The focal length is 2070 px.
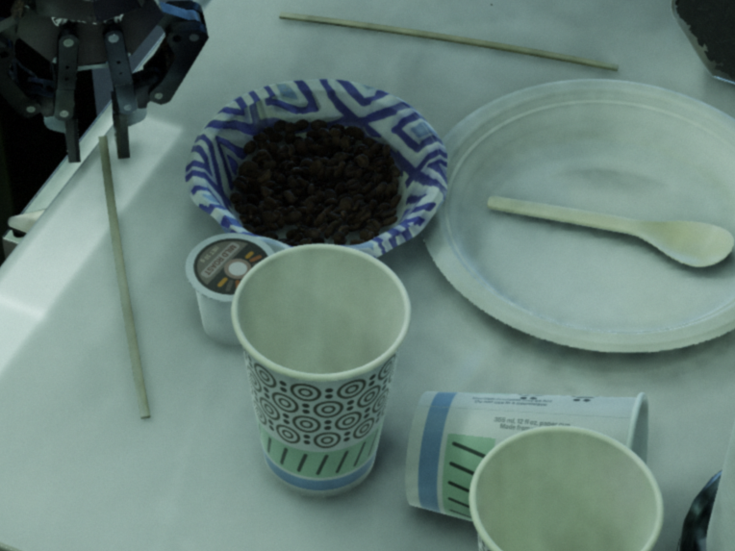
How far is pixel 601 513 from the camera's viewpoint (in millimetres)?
1002

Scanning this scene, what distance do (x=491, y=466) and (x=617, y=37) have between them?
46.2 cm

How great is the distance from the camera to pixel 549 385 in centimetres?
114.5

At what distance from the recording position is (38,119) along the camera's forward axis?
1820mm

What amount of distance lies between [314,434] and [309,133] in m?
0.268

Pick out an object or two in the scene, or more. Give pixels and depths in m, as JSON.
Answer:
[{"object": "wooden stir stick", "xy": [134, 343], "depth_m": 1.156}, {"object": "spoon", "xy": [686, 241], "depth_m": 1.214}, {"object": "paper cup", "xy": [325, 397], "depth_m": 1.013}]

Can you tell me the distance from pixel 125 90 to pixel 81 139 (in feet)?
0.471

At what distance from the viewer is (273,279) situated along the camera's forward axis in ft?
3.462

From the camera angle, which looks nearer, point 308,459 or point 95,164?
point 308,459

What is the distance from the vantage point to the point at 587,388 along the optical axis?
3.755 ft

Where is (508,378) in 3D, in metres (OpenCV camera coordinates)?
(0.078, 0.057, 1.148)

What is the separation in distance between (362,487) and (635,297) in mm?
207

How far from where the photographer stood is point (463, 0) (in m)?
1.366

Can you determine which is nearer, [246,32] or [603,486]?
[603,486]

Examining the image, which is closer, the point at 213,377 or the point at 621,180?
the point at 213,377

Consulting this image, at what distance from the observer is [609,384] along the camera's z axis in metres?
1.147

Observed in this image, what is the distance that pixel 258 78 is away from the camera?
1.310m

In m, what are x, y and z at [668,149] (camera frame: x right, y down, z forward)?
(0.185, -0.077, 1.271)
